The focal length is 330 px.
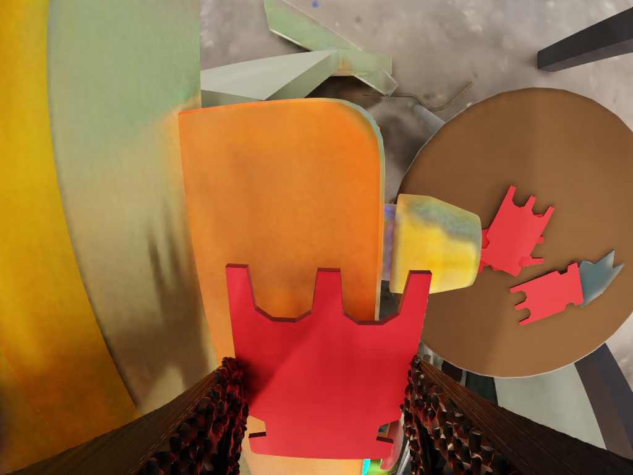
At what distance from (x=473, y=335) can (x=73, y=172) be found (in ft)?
1.18

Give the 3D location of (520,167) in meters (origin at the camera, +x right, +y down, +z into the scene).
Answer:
(0.178, -0.061, 0.245)

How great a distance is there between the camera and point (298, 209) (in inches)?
3.73

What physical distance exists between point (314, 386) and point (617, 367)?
475mm

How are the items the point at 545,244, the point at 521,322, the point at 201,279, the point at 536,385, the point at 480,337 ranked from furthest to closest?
the point at 536,385 > the point at 480,337 > the point at 521,322 > the point at 545,244 > the point at 201,279

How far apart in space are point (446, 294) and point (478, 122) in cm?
16.6

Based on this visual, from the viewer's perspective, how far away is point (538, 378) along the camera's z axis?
430 mm

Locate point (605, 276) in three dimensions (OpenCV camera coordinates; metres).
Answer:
(0.294, 0.039, 0.243)

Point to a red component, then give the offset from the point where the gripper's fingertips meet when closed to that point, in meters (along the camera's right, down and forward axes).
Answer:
[286, 366], offset (-0.011, -0.006, -0.007)

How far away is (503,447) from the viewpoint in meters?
0.04

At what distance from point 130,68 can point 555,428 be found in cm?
57.3

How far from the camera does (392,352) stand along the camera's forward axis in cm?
8.3

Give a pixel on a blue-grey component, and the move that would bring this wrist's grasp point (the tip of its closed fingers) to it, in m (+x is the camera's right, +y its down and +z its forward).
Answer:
(602,274), offset (0.287, -0.004, 0.151)

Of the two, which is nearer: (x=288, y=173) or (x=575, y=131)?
(x=288, y=173)

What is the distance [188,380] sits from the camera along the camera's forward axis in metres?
0.11

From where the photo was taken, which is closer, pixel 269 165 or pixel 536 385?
pixel 269 165

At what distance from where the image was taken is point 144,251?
0.09 m

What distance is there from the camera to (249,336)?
0.08 metres

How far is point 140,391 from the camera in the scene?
8.7 cm
